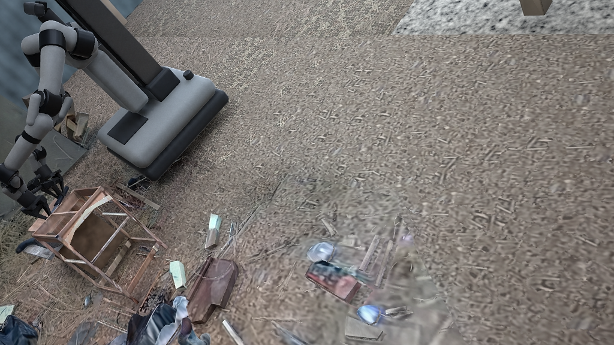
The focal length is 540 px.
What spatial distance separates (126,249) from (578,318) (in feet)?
5.265

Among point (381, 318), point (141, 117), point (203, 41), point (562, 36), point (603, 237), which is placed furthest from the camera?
point (203, 41)

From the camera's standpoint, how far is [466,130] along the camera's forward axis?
5.294 feet

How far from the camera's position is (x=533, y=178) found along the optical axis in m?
1.394

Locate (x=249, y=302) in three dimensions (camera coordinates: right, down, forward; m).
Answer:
(-0.173, 0.388, 1.623)

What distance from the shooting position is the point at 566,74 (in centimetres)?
155.3

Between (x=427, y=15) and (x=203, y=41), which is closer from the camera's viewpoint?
(x=427, y=15)

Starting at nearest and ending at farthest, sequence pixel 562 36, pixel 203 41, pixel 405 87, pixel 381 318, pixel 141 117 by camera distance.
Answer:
pixel 381 318, pixel 562 36, pixel 405 87, pixel 141 117, pixel 203 41

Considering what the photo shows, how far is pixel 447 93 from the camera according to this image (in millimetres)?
1755

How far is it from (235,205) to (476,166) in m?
0.868

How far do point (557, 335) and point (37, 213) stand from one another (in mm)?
1741

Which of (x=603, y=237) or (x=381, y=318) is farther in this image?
(x=381, y=318)

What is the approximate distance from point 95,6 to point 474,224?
5.307ft

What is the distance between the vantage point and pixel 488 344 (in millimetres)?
1191

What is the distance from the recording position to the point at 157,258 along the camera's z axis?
6.585ft

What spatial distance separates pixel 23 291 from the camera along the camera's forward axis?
2337 mm

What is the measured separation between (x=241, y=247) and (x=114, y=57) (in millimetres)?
975

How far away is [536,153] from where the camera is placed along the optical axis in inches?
56.56

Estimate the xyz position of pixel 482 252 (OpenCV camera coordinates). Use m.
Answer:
(0.432, 0.197, 1.338)

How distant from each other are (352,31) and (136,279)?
4.333ft

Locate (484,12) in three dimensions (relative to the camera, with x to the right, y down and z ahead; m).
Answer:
(0.626, -0.567, 1.919)

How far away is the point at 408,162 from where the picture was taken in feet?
5.417

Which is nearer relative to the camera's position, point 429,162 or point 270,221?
point 429,162
